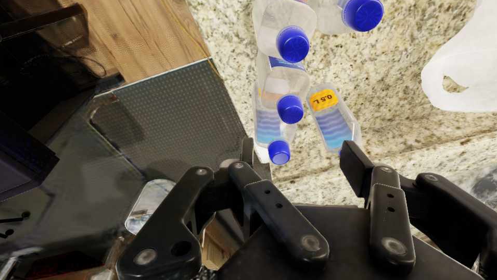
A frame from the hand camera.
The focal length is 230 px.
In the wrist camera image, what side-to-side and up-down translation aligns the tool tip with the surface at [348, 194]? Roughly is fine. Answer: Approximately 17 cm right and 24 cm down.
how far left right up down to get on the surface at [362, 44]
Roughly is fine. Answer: Move the gripper 16 cm right and 7 cm up.
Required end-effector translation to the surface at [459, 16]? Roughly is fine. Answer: Should be 32 cm right, 11 cm up and 27 cm forward.
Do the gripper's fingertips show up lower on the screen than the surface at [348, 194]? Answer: No.
